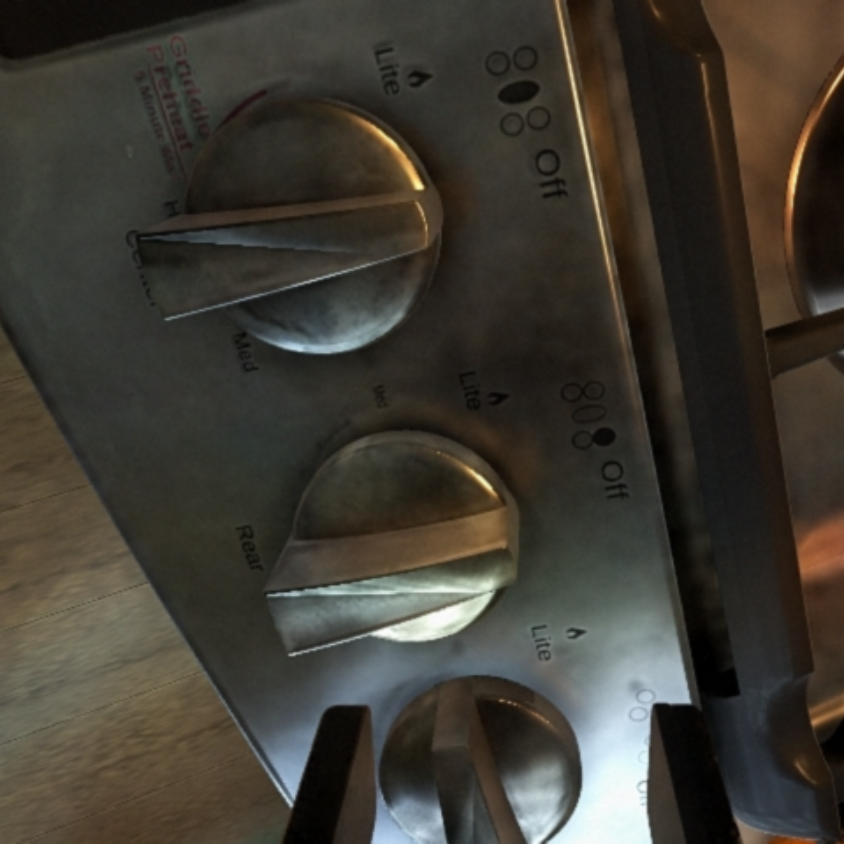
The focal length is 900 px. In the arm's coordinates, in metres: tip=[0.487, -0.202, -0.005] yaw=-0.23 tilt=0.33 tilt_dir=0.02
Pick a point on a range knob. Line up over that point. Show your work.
Range knob: pixel (356, 544)
Spot straight below the gripper: (439, 599)
Gap right in the picture: about -0.014 m
Gap up in the picture: about 0.007 m
Picture right, in the arm's axes = (cos(yaw), sin(yaw)) = (cos(-0.23), sin(-0.23)) = (0.974, -0.228)
Picture up, in the arm's axes = (-sin(yaw), cos(yaw)) = (0.228, 0.974)
Move = gap right * picture right + gap up * picture up = -0.014 * (0.974, -0.228) + 0.007 * (0.228, 0.974) = (-0.012, 0.010) m
Target = tip + move = (0.487, -0.202) + (-0.012, 0.010) = (0.475, -0.192) m
Length of the move = sqrt((-0.012)^2 + 0.010^2) = 0.016 m
Lined up before moving (within 0.02 m)? 0.016 < 0.02, so yes
